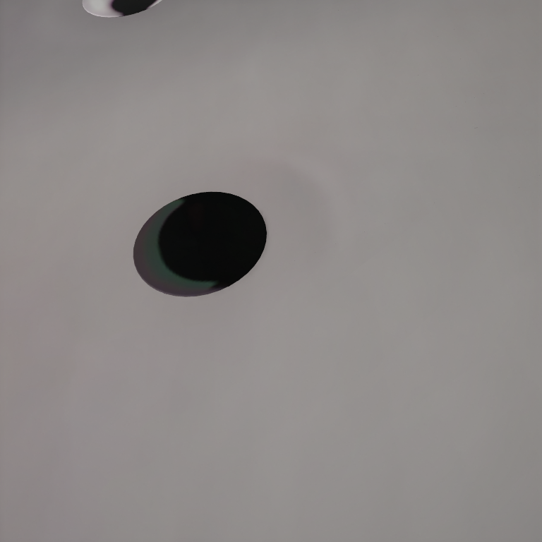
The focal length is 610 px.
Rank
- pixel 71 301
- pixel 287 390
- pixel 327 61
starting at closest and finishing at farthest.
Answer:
pixel 287 390
pixel 71 301
pixel 327 61

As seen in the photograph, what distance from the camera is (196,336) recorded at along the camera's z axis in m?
0.193

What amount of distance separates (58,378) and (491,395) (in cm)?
12.8

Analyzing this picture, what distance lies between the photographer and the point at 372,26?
0.936 feet

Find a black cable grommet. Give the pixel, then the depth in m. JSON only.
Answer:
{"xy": [197, 224], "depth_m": 0.222}

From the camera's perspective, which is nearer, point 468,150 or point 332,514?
point 332,514

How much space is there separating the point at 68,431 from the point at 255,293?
0.070 m

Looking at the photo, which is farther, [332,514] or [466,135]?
[466,135]

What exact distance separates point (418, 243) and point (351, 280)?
27 millimetres

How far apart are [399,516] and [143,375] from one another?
0.277 ft

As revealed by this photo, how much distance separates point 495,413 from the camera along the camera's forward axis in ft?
0.537

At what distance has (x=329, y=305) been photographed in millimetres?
193

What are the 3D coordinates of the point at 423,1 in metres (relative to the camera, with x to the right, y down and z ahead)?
(0.072, -0.129, 0.292)

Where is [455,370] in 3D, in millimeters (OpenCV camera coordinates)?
(52, 28, 173)

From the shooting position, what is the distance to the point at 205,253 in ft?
0.698

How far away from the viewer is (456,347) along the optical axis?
177 mm

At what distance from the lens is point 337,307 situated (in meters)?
0.192

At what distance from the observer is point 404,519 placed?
0.495 ft
